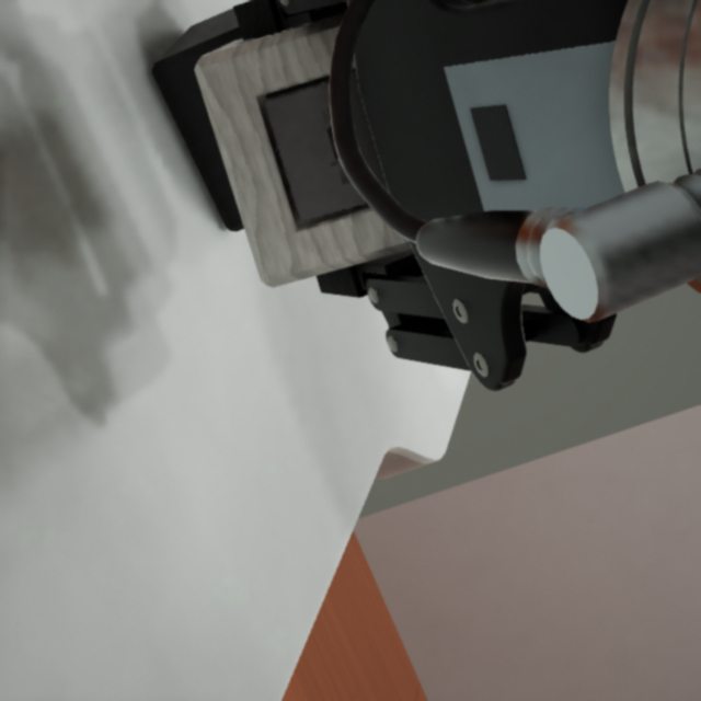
Is pixel (283, 551) at less than 30 in from the camera? True or false? Answer: True
Length of the straight line joining pixel (283, 551) and pixel (194, 311)? Answer: ~2.4 in
Estimate depth: pixel (265, 380). Answer: ~16.2 in
How far does pixel (410, 29) lie from the point of view of this shot? Answer: ~10.5 in
Work out how far pixel (91, 0) is from pixel (60, 676). Answer: ~7.2 in
What's the range from the camera to pixel (578, 144)? Answer: ~9.2 in
Tell me the distance from the viewpoint to pixel (91, 0). Answer: ~15.2 in
